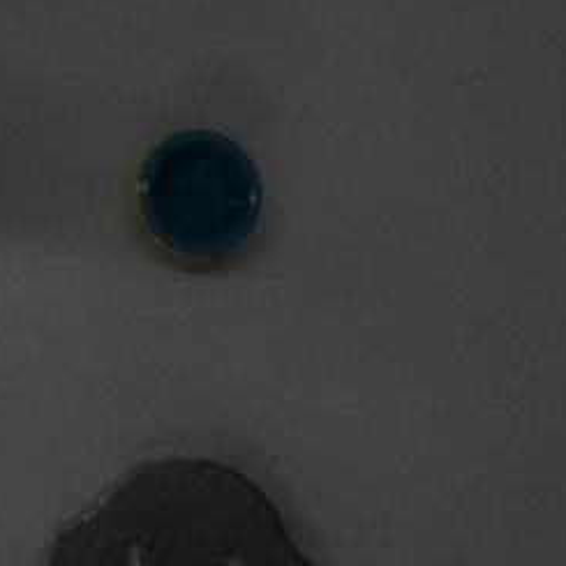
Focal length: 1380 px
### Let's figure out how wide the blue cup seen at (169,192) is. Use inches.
3.1

